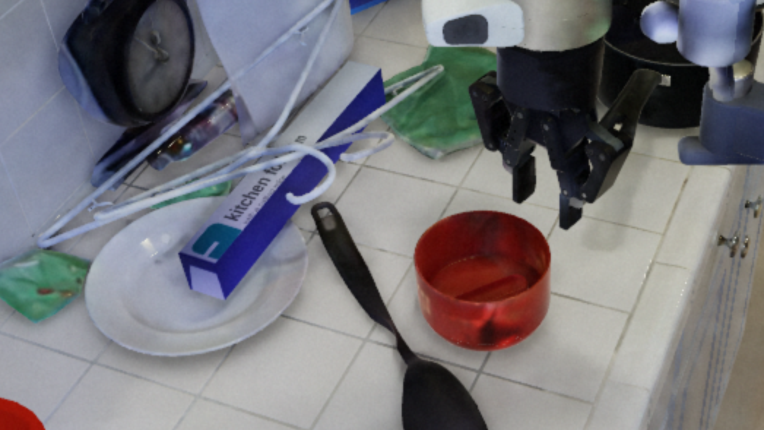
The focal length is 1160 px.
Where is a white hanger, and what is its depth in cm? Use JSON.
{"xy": [259, 148], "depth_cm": 115.1}
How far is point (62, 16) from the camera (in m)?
1.139
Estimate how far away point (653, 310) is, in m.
1.062
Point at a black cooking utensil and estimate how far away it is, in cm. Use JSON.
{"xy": [446, 423], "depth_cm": 95.3}
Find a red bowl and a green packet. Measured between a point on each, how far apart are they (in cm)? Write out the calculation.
Red bowl: pixel (484, 291), depth: about 106.0 cm
Green packet: pixel (48, 283), depth: about 112.0 cm
Difference across the image: about 41.7 cm
Depth difference = 112.0 - 106.0 = 6.0 cm
Distance = sqrt(difference across the image^2 + depth difference^2) = sqrt(41.7^2 + 6.0^2) = 42.1 cm
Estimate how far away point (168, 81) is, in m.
1.242
